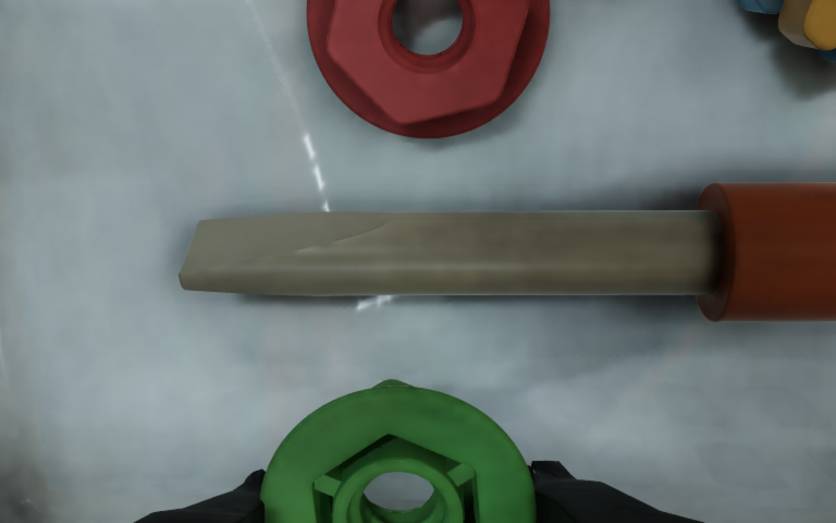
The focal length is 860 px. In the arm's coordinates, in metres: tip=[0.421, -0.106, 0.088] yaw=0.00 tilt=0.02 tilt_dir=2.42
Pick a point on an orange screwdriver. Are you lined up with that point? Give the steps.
Orange screwdriver: at (757, 236)
Where the gripper would land: (410, 402)
Gap right in the picture ≈ 0.047 m
Gap up in the picture ≈ 0.036 m
Picture right, in the arm's axes = (cos(yaw), sin(yaw)) = (cos(0.00), sin(0.00)) = (1.000, 0.000)
Picture up, in the arm's axes = (-sin(yaw), cos(yaw)) = (0.000, 1.000)
Move = gap right * picture right + gap up * picture up = 0.047 * (1.000, 0.000) + 0.036 * (0.000, 1.000) = (0.047, 0.036) m
Goal = tip + move = (0.421, -0.106) + (0.047, 0.036) = (0.468, -0.070) m
Distance to move = sqrt(0.047^2 + 0.036^2) = 0.059 m
Lined up (within 0.02 m)? 0.059 >= 0.02, so no
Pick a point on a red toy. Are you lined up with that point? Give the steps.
Red toy: at (486, 68)
Where the gripper would land: (410, 402)
Gap right in the picture ≈ 0.011 m
Gap up in the picture ≈ 0.057 m
Picture right, in the arm's axes = (cos(yaw), sin(yaw)) = (cos(0.00), sin(0.00)) = (1.000, 0.000)
Picture up, in the arm's axes = (-sin(yaw), cos(yaw)) = (0.000, 1.000)
Move = gap right * picture right + gap up * picture up = 0.011 * (1.000, 0.000) + 0.057 * (0.000, 1.000) = (0.011, 0.057) m
Goal = tip + move = (0.421, -0.106) + (0.011, 0.057) = (0.432, -0.049) m
Distance to move = sqrt(0.011^2 + 0.057^2) = 0.058 m
Lined up (within 0.02 m)? 0.058 >= 0.02, so no
